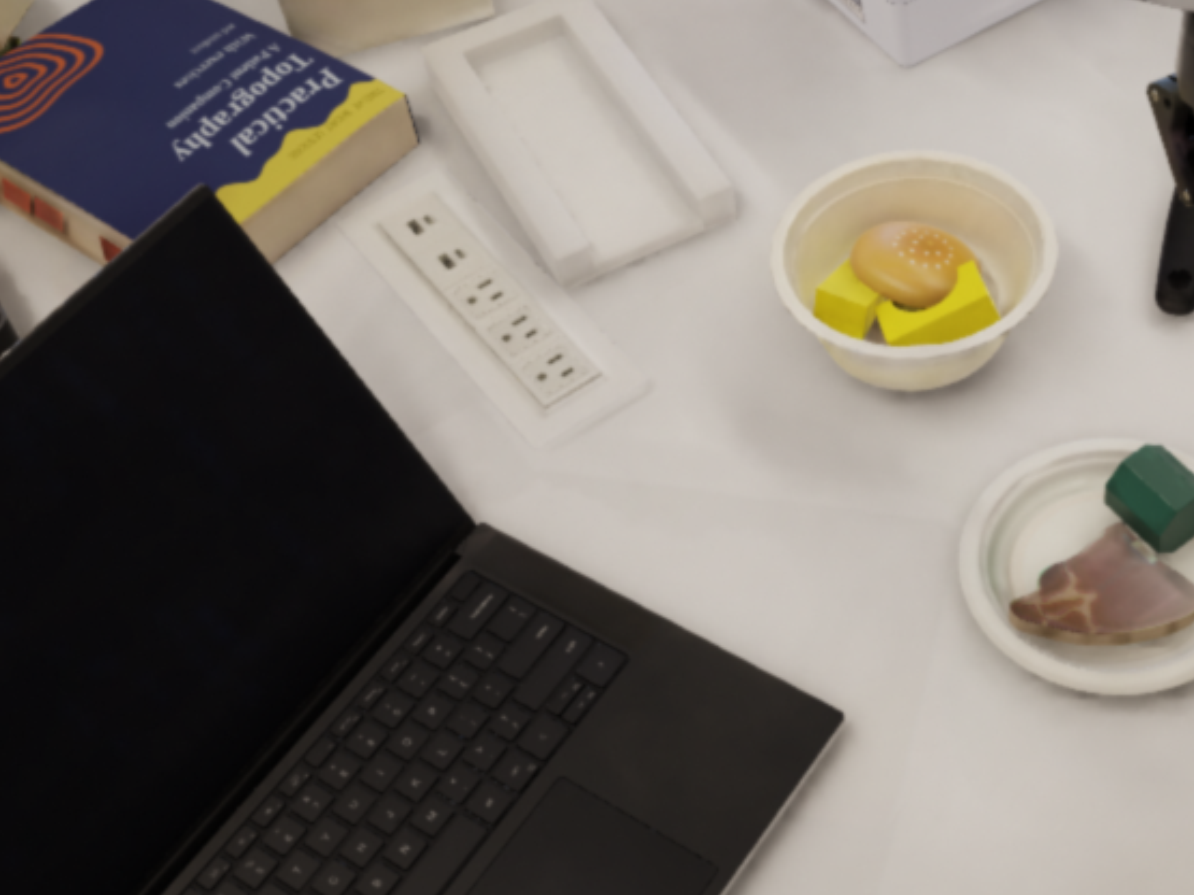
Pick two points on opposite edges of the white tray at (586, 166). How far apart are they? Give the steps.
True size ≈ 11.6 cm
Edge pixels: (496, 184), (653, 83)
Size in the image = √((653 - 496)² + (184 - 83)²) = 187 px
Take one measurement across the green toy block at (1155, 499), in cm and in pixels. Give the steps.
True size ≈ 4.1 cm
Edge pixels: (1131, 526), (1187, 467)
Size in the image = √((1187 - 1131)² + (526 - 467)²) = 81 px
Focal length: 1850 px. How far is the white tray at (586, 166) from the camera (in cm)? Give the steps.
Depth = focal length · true size / size in the image = 1850 · 11.6 / 187 = 114.8 cm
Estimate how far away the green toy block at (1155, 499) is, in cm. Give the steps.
Depth = focal length · true size / size in the image = 1850 · 4.1 / 81 = 93.6 cm
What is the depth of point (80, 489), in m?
0.82
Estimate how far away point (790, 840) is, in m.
0.85
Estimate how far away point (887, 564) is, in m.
0.94
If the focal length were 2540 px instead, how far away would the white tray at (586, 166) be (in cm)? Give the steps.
Depth = focal length · true size / size in the image = 2540 · 11.6 / 187 = 157.6 cm
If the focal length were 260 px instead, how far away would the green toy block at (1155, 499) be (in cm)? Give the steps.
Depth = focal length · true size / size in the image = 260 · 4.1 / 81 = 13.2 cm
